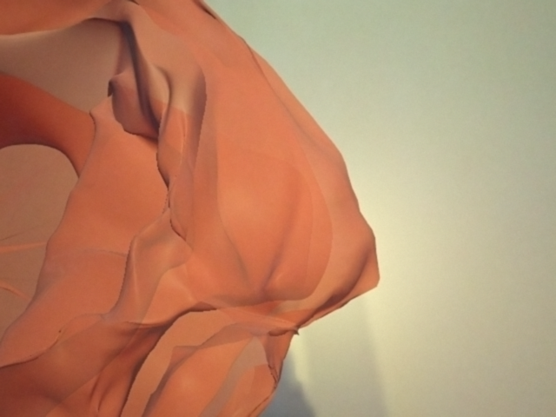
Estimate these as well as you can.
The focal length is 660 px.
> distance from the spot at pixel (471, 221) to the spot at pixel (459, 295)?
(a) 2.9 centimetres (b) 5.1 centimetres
(a) 2.9 centimetres
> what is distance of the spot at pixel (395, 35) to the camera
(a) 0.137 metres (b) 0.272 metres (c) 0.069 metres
(b) 0.272 metres
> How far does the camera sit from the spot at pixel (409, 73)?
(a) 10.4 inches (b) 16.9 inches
(a) 10.4 inches
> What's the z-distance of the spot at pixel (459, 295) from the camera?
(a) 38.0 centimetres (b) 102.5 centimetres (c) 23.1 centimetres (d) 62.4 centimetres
(c) 23.1 centimetres
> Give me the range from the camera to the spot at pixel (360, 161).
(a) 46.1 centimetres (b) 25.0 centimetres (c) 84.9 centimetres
(b) 25.0 centimetres
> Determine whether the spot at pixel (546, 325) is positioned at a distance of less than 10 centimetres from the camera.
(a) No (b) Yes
(a) No
